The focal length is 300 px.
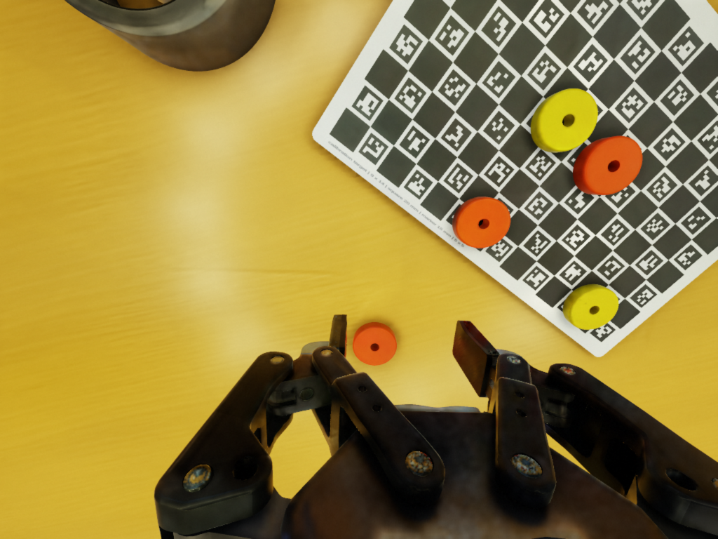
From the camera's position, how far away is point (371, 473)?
0.235 ft

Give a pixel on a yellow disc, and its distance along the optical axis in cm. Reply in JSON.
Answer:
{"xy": [583, 109], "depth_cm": 18.5}

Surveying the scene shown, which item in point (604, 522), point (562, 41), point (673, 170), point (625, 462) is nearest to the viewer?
point (604, 522)

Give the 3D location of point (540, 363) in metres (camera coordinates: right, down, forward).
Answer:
(0.161, 0.083, 0.262)

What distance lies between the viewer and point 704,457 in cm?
7.9

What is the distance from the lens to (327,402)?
118 millimetres

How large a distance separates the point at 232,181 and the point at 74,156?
111 millimetres

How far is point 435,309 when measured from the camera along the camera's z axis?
0.247m

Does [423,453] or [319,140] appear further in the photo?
[319,140]

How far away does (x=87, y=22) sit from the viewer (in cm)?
19.0

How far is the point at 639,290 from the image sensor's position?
23.5cm

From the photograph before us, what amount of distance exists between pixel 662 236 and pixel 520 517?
25.9cm

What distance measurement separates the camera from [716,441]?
289 mm

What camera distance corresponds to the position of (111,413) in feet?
0.882

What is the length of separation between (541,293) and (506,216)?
0.077 meters

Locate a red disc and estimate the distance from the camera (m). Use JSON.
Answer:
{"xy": [381, 349], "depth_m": 0.245}

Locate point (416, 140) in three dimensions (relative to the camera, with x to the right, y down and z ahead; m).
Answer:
(0.039, -0.088, 0.201)

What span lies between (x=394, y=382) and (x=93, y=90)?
1.030 feet

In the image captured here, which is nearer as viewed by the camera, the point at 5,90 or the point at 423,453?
the point at 423,453
